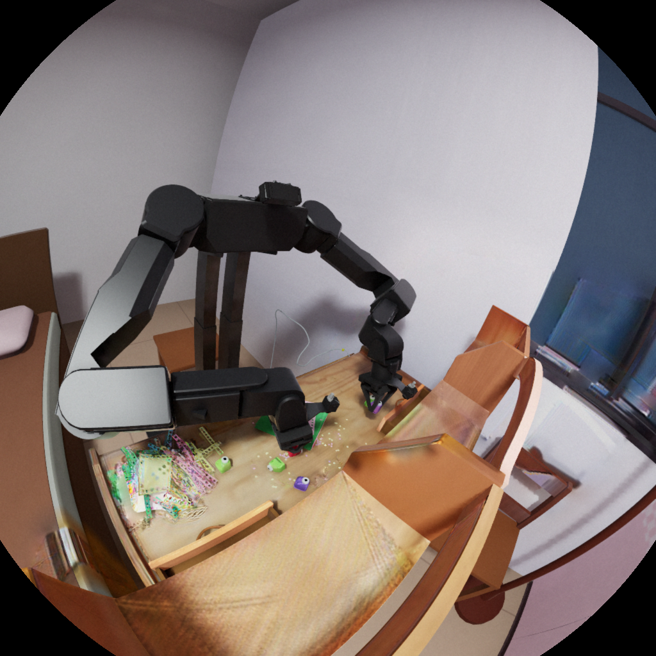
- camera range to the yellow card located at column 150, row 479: 38.3 centimeters
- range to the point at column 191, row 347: 127.7 centimeters
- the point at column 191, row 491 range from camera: 42.6 centimeters
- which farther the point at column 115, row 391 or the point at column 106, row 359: The point at column 106, row 359
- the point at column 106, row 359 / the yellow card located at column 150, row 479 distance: 24.9 centimeters
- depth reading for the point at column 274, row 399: 41.0 centimeters
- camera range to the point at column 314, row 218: 66.3 centimeters
